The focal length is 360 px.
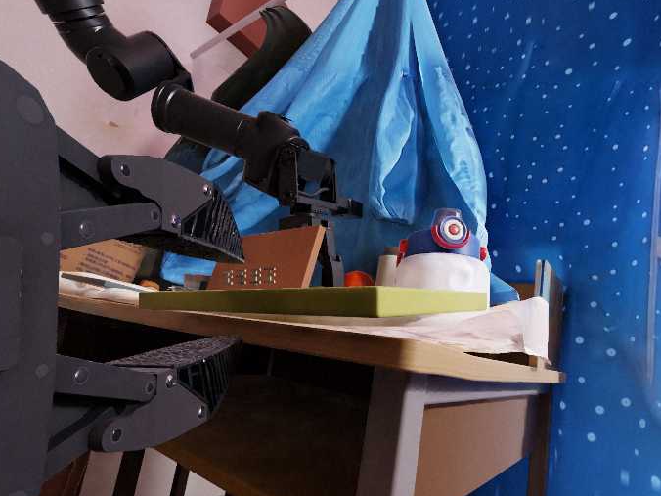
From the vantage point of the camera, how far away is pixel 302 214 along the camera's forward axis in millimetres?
608

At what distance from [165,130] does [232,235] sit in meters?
0.61

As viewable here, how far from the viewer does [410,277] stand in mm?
394

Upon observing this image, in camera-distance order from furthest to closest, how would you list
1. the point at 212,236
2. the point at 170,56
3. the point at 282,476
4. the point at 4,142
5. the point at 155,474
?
1. the point at 155,474
2. the point at 170,56
3. the point at 282,476
4. the point at 212,236
5. the point at 4,142

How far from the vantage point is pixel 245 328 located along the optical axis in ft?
0.79

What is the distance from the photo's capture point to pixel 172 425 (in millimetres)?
127

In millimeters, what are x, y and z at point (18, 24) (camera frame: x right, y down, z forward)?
(-869, -620, 1276)

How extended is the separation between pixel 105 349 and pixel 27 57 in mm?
1055

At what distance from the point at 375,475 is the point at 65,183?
184mm

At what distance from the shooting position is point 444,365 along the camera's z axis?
177 millimetres

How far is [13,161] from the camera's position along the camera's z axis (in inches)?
2.80

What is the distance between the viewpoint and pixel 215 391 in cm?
15.3

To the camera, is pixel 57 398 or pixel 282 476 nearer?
pixel 57 398

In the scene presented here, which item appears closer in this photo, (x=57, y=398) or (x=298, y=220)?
(x=57, y=398)

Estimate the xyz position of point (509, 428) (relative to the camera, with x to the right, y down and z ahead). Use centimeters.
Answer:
(21.2, 21.2, 38.0)

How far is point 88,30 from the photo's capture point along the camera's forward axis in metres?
0.65

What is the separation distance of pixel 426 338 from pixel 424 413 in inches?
2.91
